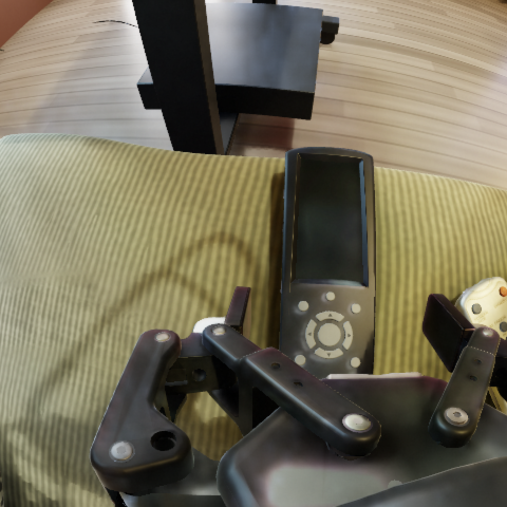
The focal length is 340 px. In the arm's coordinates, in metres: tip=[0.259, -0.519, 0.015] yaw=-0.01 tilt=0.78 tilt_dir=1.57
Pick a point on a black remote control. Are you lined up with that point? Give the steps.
Black remote control: at (320, 279)
Where the gripper would land if lowered vertically: (329, 309)
Gap right in the image ≈ -0.006 m
Gap up in the image ≈ 0.019 m
Image right, in the arm's axes = (cos(yaw), sin(yaw)) = (cos(-0.01), sin(-0.01)) = (1.000, -0.010)
Image up, in the arm's axes = (-sin(yaw), cos(yaw)) = (0.010, 1.000)
Move = gap right × image right + gap up × image up = -0.006 × (1.000, -0.010) + 0.019 × (0.010, 1.000) = (-0.006, 0.019) m
Target = tip + move = (0.259, -0.519) + (-0.006, 0.019) = (0.253, -0.500) m
Length of the move = √((-0.006)² + 0.019²) = 0.01992 m
Lined up (within 0.02 m)? 0.01992 < 0.02, so yes
